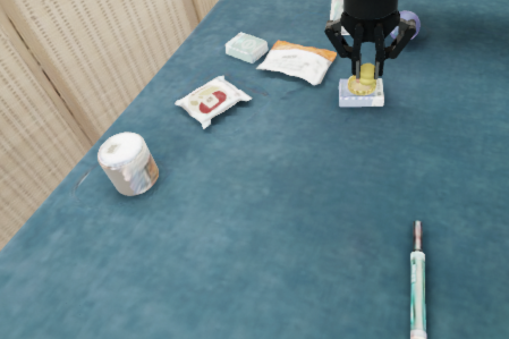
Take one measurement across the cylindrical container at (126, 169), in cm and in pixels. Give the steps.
True size ≈ 6.9 cm
Opposite edges: (110, 178), (152, 156)
Apparent size = √((152 − 110)² + (178 − 156)²) = 47 px
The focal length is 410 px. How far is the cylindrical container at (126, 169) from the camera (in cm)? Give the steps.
Distance = focal length × true size / apparent size = 410 × 6.9 / 47 = 60.2 cm
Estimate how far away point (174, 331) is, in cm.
48.0
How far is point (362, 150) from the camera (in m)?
0.627
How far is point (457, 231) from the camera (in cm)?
51.4
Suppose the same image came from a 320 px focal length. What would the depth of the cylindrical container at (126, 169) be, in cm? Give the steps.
Distance = focal length × true size / apparent size = 320 × 6.9 / 47 = 47.0 cm
